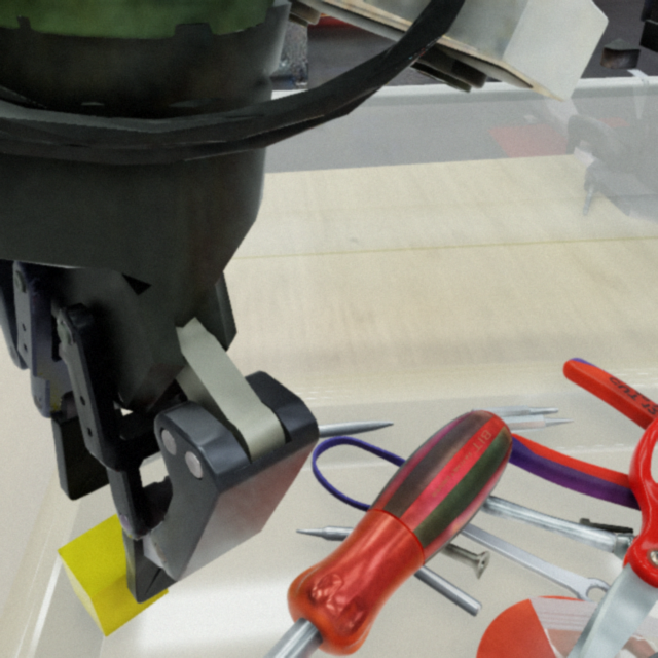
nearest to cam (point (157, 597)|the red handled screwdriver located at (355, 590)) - The red handled screwdriver located at (355, 590).
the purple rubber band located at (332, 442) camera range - 30 centimetres.
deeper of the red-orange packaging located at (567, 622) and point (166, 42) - The red-orange packaging located at (567, 622).
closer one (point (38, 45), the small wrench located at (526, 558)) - Point (38, 45).
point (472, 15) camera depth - 14 centimetres.
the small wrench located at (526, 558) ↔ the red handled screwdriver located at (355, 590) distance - 8 centimetres.
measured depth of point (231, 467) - 13 centimetres.
